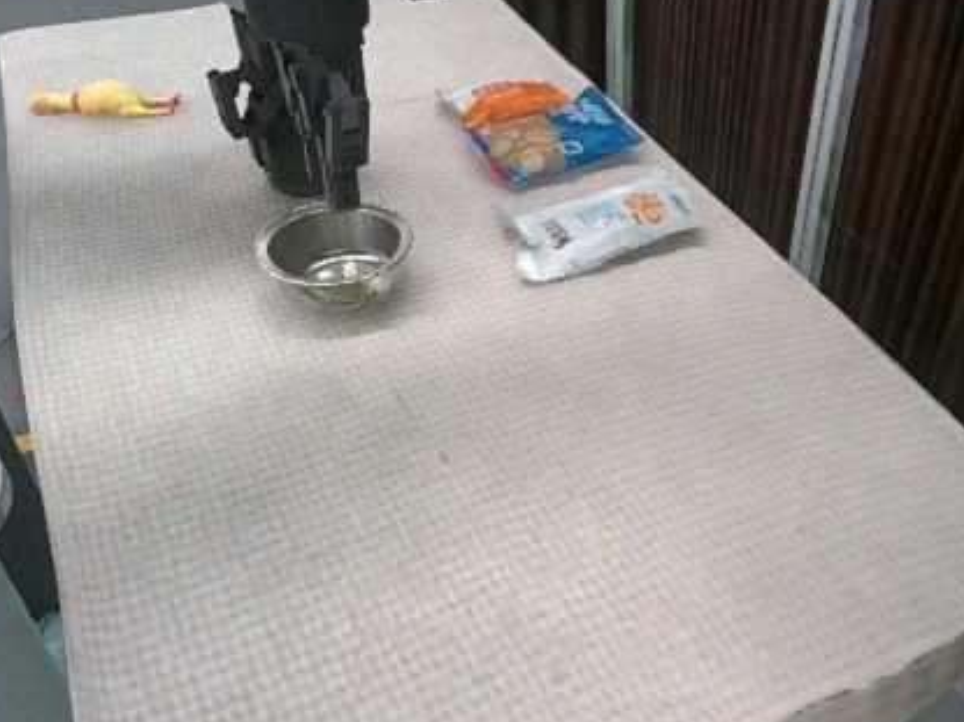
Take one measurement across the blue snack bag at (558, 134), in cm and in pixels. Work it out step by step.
Actual size ≈ 16.3 cm
Edge pixels: (478, 157), (622, 116)
Apparent size = √((622 - 478)² + (157 - 116)²) = 150 px
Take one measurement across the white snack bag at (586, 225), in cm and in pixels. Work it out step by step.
Actual size ≈ 17.0 cm
Edge pixels: (516, 244), (689, 200)
Apparent size = √((689 - 516)² + (244 - 200)²) = 179 px
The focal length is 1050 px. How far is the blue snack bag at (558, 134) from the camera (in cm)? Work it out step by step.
Distance = focal length · actual size / apparent size = 1050 · 16.3 / 150 = 114.1 cm
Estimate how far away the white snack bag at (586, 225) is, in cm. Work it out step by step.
Distance = focal length · actual size / apparent size = 1050 · 17.0 / 179 = 99.7 cm
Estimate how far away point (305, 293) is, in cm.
86.9
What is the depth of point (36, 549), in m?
1.316
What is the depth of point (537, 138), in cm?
106.3
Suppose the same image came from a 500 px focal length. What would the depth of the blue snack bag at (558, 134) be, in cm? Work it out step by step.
Distance = focal length · actual size / apparent size = 500 · 16.3 / 150 = 54.3 cm
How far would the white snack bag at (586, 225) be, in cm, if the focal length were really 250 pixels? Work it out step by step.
Distance = focal length · actual size / apparent size = 250 · 17.0 / 179 = 23.7 cm
